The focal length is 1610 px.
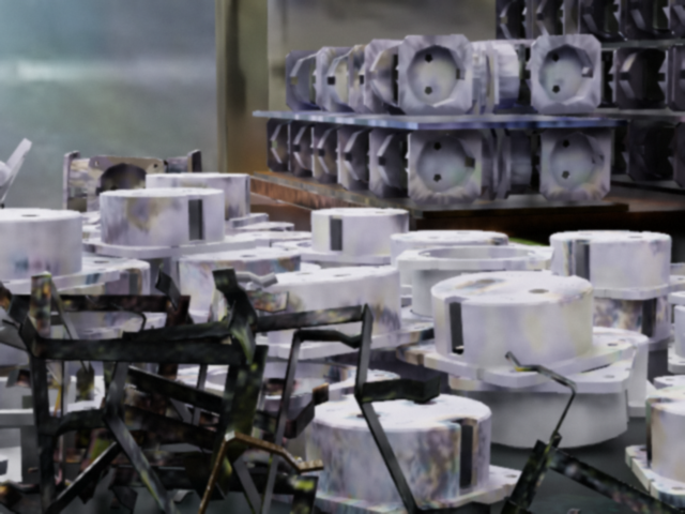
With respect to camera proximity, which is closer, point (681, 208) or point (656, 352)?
point (656, 352)

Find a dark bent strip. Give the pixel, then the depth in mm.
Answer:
[579,470], 311 mm

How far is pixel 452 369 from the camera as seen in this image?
401 mm

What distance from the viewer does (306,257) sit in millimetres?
657

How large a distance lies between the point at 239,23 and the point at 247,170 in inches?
5.13

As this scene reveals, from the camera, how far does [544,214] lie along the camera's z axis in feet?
3.133

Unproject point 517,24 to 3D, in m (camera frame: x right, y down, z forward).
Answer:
(0.152, -0.202, 1.399)

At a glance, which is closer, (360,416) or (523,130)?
(360,416)

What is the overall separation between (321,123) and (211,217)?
67.6 cm

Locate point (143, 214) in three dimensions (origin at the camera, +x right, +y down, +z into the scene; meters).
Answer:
(-0.062, -0.013, 0.506)

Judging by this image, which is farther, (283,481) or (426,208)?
(426,208)

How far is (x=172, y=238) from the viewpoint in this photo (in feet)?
1.664

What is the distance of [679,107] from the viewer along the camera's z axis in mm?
1095

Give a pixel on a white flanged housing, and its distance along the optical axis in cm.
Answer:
[528,320], 39.3 cm

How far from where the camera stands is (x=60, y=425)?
11.32 inches

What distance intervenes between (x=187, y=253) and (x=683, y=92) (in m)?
0.662

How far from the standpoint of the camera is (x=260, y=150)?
1436 mm

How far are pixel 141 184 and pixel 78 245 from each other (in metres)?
0.575

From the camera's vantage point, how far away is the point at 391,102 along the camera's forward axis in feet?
3.317
